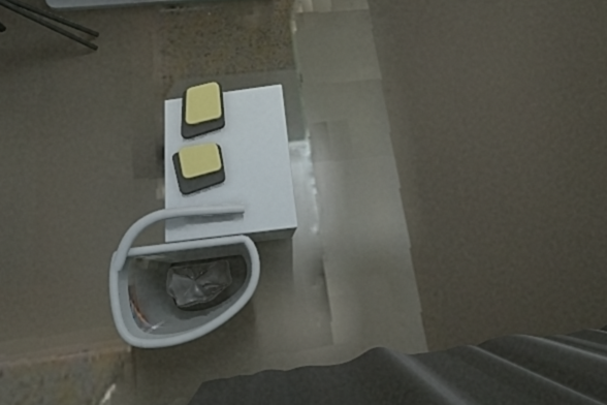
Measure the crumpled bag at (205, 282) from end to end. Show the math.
Actual span ~ 15.4 cm
Edges: (166, 288), (232, 279)
Span in pixels = sqrt((232 - 166)**2 + (288 - 279)**2) = 67 px
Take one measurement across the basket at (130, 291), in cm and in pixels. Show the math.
Actual span ~ 28.9 cm
Edges: (109, 287), (259, 262)
Span in pixels = sqrt((259 - 109)**2 + (287 - 262)**2) = 152 px
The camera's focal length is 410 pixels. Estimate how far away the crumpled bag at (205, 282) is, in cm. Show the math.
Distance = focal length * actual span / span in pixels = 410 * 15.4 / 67 = 94.2 cm
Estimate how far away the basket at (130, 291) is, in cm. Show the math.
Distance = focal length * actual span / span in pixels = 410 * 28.9 / 152 = 78.0 cm
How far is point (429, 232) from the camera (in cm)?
121.5
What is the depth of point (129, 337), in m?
0.77
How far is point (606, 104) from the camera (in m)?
1.39
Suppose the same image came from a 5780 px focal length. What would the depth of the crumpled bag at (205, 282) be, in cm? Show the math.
Distance = focal length * actual span / span in pixels = 5780 * 15.4 / 67 = 1328.5 cm
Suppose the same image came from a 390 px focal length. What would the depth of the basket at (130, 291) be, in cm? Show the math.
Distance = focal length * actual span / span in pixels = 390 * 28.9 / 152 = 74.2 cm
